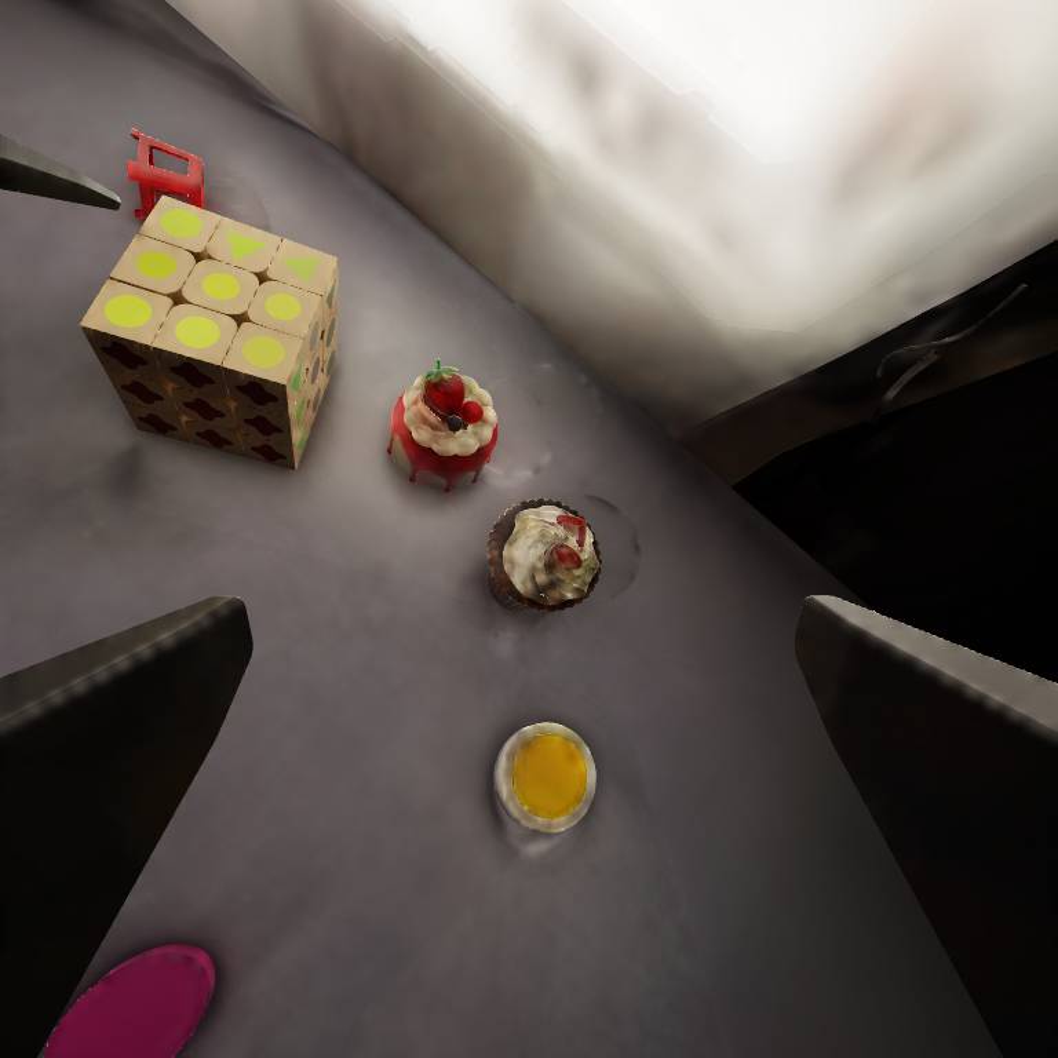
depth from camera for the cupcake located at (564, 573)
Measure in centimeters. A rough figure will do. Somewhere near 31 centimeters.
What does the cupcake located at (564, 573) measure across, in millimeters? Probably around 66 millimeters.
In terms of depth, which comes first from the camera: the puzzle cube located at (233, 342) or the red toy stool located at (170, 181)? The puzzle cube is closest.
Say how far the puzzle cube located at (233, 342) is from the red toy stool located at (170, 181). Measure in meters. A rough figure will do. 0.18 meters
